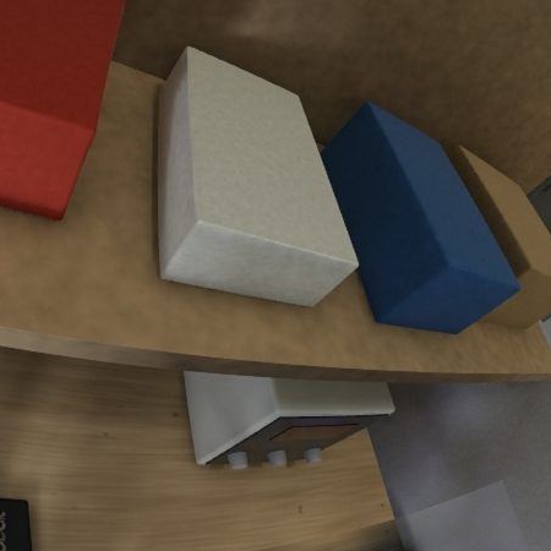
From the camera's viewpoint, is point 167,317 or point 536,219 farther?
point 536,219

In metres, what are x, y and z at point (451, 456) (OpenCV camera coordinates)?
(0.188, 0.201, 0.462)

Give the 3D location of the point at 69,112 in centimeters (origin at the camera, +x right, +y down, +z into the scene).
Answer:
(-7.2, -5.4, 14.3)

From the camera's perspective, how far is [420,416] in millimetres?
508

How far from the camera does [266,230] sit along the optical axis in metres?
0.186

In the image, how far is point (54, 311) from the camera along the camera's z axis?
15.5 cm

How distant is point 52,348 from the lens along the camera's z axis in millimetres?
157

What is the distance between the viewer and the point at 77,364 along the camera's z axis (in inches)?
16.40

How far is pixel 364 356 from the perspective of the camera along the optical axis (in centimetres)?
23.6

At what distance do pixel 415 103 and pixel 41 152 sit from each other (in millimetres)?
278

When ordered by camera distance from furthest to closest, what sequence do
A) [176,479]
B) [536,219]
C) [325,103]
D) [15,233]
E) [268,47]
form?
[176,479]
[536,219]
[325,103]
[268,47]
[15,233]

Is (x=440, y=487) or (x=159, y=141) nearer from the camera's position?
(x=159, y=141)

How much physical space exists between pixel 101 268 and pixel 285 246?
0.075m

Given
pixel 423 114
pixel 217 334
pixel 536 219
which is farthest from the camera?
pixel 536 219

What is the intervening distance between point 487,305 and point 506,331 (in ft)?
0.344

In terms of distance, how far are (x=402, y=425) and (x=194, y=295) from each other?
416 millimetres

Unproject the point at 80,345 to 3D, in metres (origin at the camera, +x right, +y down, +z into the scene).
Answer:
(-0.071, 0.026, 0.159)

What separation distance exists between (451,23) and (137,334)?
10.96 inches

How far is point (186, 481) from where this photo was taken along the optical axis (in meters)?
0.409

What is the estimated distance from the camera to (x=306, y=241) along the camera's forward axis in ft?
0.647

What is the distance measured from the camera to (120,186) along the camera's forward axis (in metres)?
0.208

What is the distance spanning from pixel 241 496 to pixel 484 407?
0.264 metres

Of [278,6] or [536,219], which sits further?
[536,219]
